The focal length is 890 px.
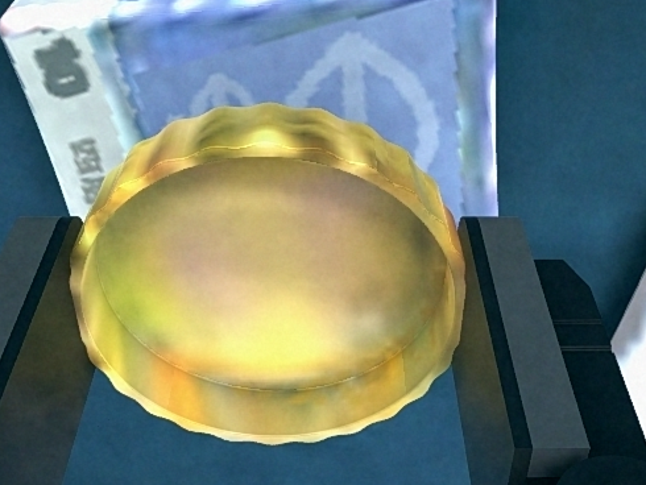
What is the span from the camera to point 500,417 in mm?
85

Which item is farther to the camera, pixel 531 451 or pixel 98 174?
pixel 98 174

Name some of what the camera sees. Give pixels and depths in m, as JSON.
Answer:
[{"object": "yellow lid", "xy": [346, 285], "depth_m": 0.115}]

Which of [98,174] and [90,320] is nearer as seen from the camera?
[90,320]

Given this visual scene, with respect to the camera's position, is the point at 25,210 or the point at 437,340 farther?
the point at 25,210

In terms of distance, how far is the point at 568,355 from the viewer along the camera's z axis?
9.3 cm

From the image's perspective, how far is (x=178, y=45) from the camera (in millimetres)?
129

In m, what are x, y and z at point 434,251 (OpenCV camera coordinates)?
(0.014, 0.001, 0.112)

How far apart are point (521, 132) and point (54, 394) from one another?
100 millimetres

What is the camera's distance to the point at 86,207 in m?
0.15

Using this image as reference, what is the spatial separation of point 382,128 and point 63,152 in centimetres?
5.0

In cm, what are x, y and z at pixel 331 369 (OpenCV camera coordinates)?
(0.1, 1.8, 12.5)

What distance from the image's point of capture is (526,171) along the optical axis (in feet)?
0.56

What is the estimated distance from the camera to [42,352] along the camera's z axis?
95 millimetres

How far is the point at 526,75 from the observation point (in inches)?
6.19

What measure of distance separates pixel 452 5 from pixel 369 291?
0.140 ft

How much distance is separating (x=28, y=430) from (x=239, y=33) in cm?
6.4

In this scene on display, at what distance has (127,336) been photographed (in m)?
0.12
